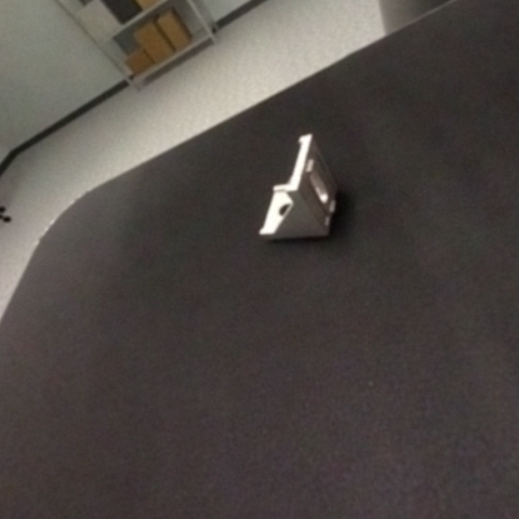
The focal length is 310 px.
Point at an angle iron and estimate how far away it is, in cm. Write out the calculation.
Location: (310, 218)
Opposite edges: (293, 237), (320, 151)
Span in the image = sqrt((320 - 293)**2 + (237 - 151)**2) = 90 px
True span ~ 4.7 cm
Distance = focal length * true span / span in the image = 310 * 4.7 / 90 = 16.2 cm
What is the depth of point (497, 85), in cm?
17.6
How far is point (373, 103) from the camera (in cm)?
21.4
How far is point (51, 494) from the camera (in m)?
0.145
